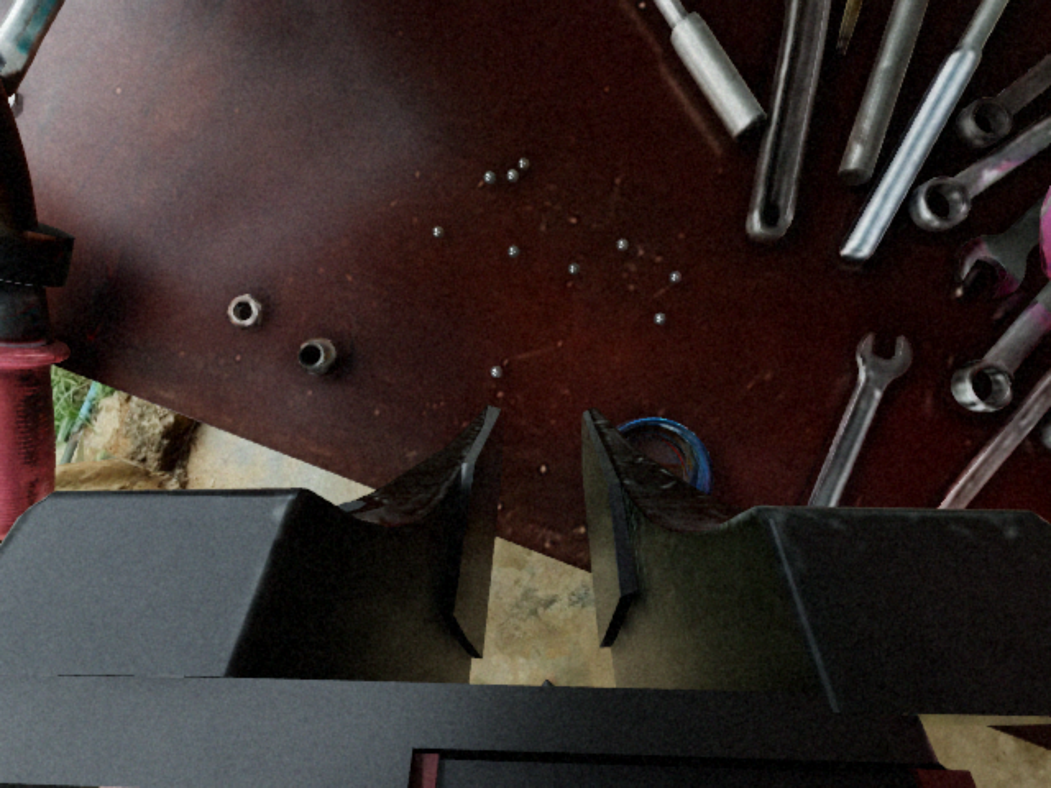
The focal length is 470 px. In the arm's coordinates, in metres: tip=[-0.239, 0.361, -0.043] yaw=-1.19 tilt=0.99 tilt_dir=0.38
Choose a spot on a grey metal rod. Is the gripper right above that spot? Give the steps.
Grey metal rod: pixel (902, 28)
Spot straight below the gripper: (540, 407)
Offset right in the image: about 0.137 m
Offset up in the image: about 0.145 m
Image right, in the arm's axes = (cos(yaw), sin(yaw)) = (cos(-1.19), sin(-1.19)) = (0.372, -0.928)
Image up, in the arm's axes = (-sin(yaw), cos(yaw)) = (0.928, 0.372)
Move = offset right * image right + offset up * image up = 0.137 * (0.372, -0.928) + 0.145 * (0.928, 0.372) = (0.186, -0.073) m
New position = tip + move = (-0.239, 0.361) + (0.186, -0.073) = (-0.053, 0.288) m
Distance to move = sqrt(0.186^2 + (-0.073)^2) = 0.200 m
Lined up (within 0.02 m)? 0.200 >= 0.02, so no
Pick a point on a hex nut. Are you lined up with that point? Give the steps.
Hex nut: pixel (230, 317)
Spot straight below the gripper: (540, 407)
Offset right in the image: about -0.125 m
Offset up in the image: about 0.035 m
Image right, in the arm's axes = (cos(yaw), sin(yaw)) = (cos(-1.19), sin(-1.19)) = (0.372, -0.928)
Image up, in the arm's axes = (-sin(yaw), cos(yaw)) = (0.928, 0.372)
Move = offset right * image right + offset up * image up = -0.125 * (0.372, -0.928) + 0.035 * (0.928, 0.372) = (-0.014, 0.129) m
New position = tip + move = (-0.239, 0.361) + (-0.014, 0.129) = (-0.253, 0.490) m
Distance to move = sqrt((-0.014)^2 + 0.129^2) = 0.130 m
Lined up (within 0.02 m)? 0.130 >= 0.02, so no
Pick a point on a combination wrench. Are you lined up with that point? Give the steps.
Combination wrench: pixel (1035, 76)
Spot straight below the gripper: (540, 407)
Offset right in the image: about 0.192 m
Offset up in the image: about 0.130 m
Image right, in the arm's axes = (cos(yaw), sin(yaw)) = (cos(-1.19), sin(-1.19)) = (0.372, -0.928)
Image up, in the arm's axes = (-sin(yaw), cos(yaw)) = (0.928, 0.372)
Move = offset right * image right + offset up * image up = 0.192 * (0.372, -0.928) + 0.130 * (0.928, 0.372) = (0.192, -0.130) m
New position = tip + move = (-0.239, 0.361) + (0.192, -0.130) = (-0.047, 0.231) m
Distance to move = sqrt(0.192^2 + (-0.130)^2) = 0.232 m
Lined up (within 0.02 m)? 0.232 >= 0.02, so no
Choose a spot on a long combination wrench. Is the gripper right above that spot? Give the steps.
Long combination wrench: pixel (1040, 137)
Spot straight below the gripper: (540, 407)
Offset right in the image: about 0.192 m
Offset up in the image: about 0.105 m
Image right, in the arm's axes = (cos(yaw), sin(yaw)) = (cos(-1.19), sin(-1.19)) = (0.372, -0.928)
Image up, in the arm's axes = (-sin(yaw), cos(yaw)) = (0.928, 0.372)
Move = offset right * image right + offset up * image up = 0.192 * (0.372, -0.928) + 0.105 * (0.928, 0.372) = (0.169, -0.139) m
New position = tip + move = (-0.239, 0.361) + (0.169, -0.139) = (-0.070, 0.222) m
Distance to move = sqrt(0.169^2 + (-0.139)^2) = 0.219 m
Lined up (within 0.02 m)? 0.219 >= 0.02, so no
